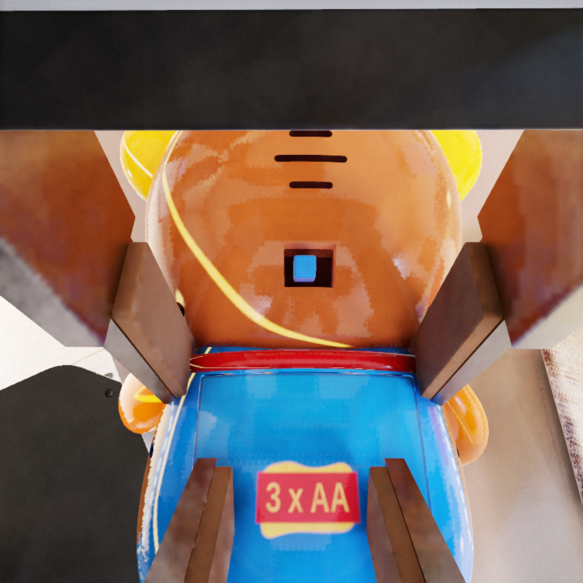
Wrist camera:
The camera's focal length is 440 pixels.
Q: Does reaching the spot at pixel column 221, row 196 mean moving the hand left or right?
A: Left
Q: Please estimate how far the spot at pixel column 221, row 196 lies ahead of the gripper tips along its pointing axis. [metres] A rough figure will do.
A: Approx. 0.03 metres
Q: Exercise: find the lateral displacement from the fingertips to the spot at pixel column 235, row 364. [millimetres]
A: 15 millimetres left
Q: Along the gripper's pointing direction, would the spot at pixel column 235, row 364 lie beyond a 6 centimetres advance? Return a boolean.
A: False
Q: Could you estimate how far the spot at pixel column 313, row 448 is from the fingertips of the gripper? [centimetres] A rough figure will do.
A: Approx. 1 centimetre
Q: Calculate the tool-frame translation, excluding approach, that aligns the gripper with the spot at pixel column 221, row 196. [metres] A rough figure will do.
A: 0.02 metres left and 0.06 metres up
